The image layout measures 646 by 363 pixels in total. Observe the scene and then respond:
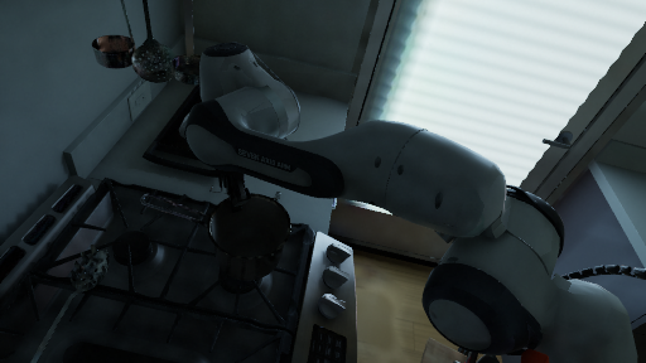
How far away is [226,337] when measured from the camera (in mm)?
811

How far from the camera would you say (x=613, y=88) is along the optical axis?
1.37 meters

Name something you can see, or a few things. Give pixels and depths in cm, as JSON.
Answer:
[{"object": "pot", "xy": [239, 236], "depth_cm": 88.0}, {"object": "hanging slotted spoon", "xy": [153, 43], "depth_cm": 69.5}, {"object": "range knob", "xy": [336, 275], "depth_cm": 87.8}]

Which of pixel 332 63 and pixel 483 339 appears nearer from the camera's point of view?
pixel 483 339

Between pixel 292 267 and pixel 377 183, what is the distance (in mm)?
538

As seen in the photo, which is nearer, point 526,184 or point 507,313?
point 507,313

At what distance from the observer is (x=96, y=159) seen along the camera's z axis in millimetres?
1019

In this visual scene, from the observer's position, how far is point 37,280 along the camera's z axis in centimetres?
75.0

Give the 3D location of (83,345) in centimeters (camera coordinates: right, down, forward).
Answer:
(-43.2, 29.7, 71.1)

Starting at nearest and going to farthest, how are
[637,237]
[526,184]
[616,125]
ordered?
[637,237] → [616,125] → [526,184]

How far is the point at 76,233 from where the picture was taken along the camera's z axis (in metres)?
0.86

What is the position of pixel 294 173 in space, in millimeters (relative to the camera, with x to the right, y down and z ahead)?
(-34, -10, 477)

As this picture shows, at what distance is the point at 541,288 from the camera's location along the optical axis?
0.41 m

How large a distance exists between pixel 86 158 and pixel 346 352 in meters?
0.77

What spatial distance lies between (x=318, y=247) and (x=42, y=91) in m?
0.67

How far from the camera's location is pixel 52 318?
77.1cm

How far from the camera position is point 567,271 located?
5.090 feet

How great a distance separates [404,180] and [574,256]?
1.45 m
